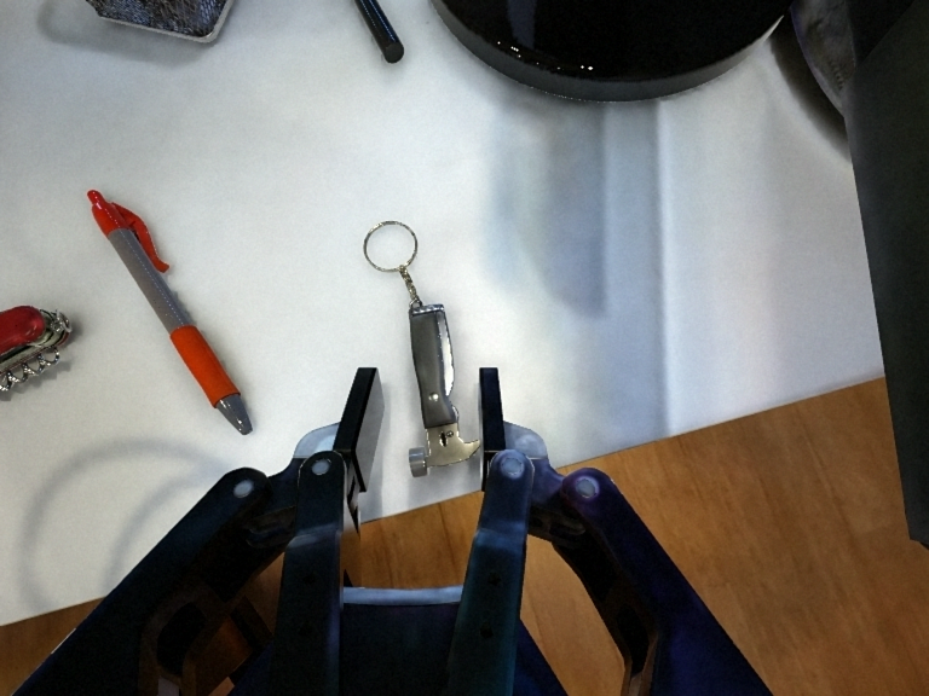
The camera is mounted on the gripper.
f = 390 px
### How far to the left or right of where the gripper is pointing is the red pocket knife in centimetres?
16.8 cm to the left.

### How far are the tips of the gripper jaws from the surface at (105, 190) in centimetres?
19.7 cm.

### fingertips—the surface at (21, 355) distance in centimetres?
18.7 cm.

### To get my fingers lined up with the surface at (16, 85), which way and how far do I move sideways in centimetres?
22.8 cm to the left.

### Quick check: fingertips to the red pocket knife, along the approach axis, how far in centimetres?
3.3 cm.

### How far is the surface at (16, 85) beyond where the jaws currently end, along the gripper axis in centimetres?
14.6 cm.

